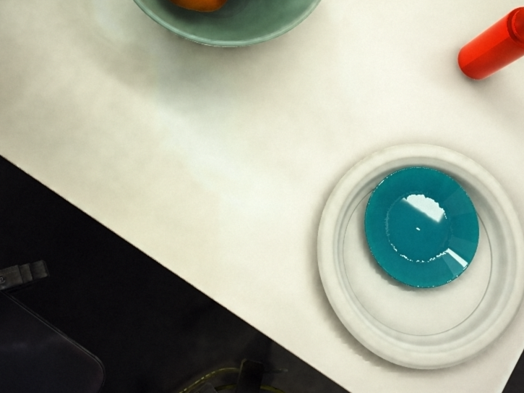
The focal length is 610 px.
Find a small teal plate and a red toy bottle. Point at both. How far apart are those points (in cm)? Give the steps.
Small teal plate: pixel (435, 221), depth ≈ 50.9 cm
Red toy bottle: pixel (478, 52), depth ≈ 51.2 cm
Difference across the image ≈ 14.7 cm
Depth difference = 51.2 - 50.9 = 0.3 cm
Total distance = √(difference across the image² + depth difference²) = √(14.7² + 0.3²) = 14.7 cm
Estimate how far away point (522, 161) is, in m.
0.54
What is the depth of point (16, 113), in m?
0.49
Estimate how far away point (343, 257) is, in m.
0.49
